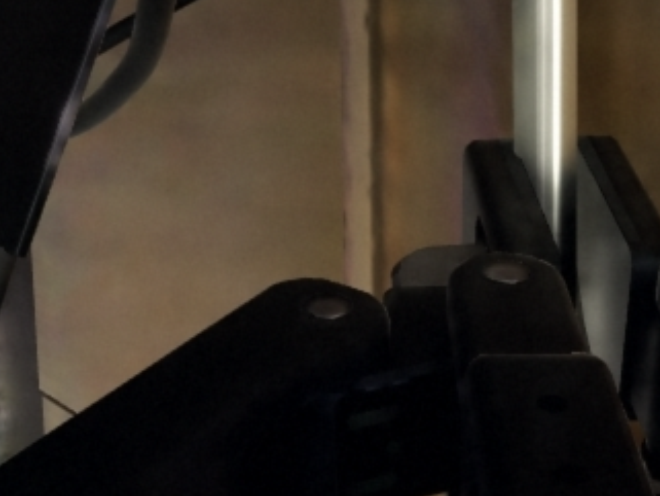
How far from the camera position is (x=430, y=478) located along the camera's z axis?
0.420 feet

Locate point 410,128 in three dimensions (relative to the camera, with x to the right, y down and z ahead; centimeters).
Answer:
(1.5, -2.2, 24.0)

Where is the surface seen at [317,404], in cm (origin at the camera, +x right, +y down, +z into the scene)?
(-0.1, 1.5, 12.1)

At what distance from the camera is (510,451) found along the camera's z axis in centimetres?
9.4

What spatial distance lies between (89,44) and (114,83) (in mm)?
76

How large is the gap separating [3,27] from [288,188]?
43.4cm

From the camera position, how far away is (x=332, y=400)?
0.396 feet

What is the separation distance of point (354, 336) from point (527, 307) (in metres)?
0.02

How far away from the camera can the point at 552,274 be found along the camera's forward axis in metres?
0.13

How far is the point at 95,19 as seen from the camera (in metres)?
0.13

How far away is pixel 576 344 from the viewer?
0.376ft

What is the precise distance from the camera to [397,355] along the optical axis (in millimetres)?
125

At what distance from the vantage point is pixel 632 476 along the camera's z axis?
0.09 metres

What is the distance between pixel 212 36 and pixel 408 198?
0.37 m

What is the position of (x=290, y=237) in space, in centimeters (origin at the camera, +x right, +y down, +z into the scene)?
(-1.7, -0.5, 56.0)

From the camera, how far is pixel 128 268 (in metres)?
0.70
